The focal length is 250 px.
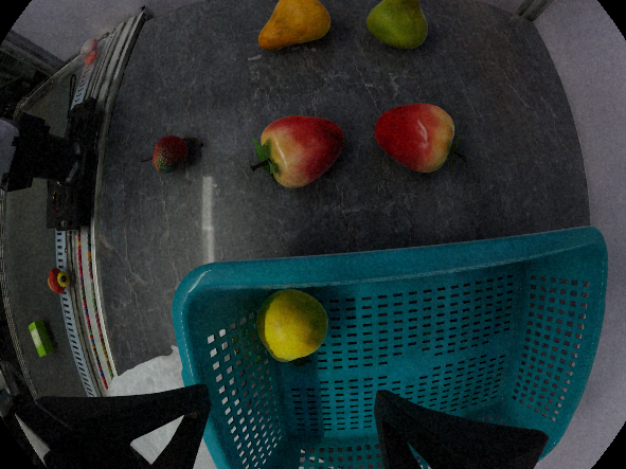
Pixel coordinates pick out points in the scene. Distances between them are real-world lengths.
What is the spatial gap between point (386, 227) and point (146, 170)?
277mm

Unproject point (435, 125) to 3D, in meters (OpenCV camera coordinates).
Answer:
(0.097, -0.086, 0.169)

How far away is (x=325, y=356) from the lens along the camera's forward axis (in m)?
0.231

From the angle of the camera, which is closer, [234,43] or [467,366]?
[467,366]

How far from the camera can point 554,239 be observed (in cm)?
11.5

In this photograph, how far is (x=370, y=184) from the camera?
0.758ft

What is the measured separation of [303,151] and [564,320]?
298 mm

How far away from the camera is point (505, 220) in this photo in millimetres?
221

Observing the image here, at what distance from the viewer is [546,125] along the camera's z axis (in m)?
0.214

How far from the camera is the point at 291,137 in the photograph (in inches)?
7.02

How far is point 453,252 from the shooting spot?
0.398 feet

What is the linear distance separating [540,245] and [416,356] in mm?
166

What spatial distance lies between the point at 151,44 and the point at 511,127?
0.519 meters

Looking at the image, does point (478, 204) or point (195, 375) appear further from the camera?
point (478, 204)

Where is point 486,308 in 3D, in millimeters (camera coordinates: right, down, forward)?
(187, 81, 218)

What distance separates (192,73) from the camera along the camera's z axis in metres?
0.246

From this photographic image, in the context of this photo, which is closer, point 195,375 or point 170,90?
point 195,375
